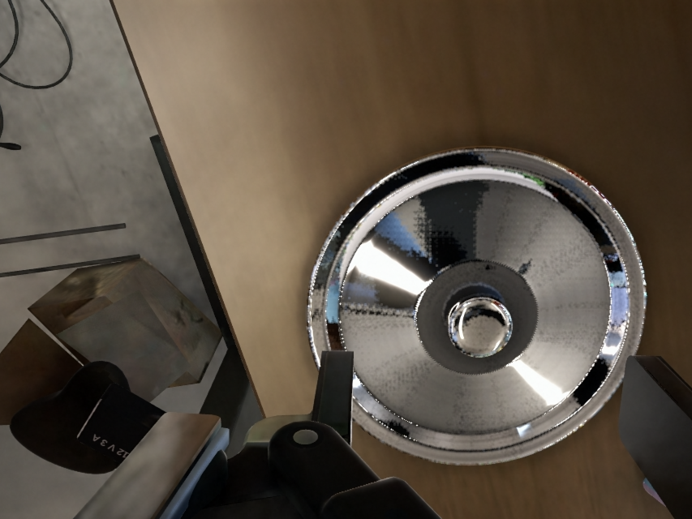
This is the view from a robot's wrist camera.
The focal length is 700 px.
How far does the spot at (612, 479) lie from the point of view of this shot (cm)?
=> Roughly 21.9 centimetres
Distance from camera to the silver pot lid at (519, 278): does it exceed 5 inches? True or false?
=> True
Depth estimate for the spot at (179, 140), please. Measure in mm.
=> Roughly 192 millimetres
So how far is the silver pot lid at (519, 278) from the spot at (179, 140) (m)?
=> Roughly 0.102 metres
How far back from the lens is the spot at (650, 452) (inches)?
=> Roughly 5.7 inches
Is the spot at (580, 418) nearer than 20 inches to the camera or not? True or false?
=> True
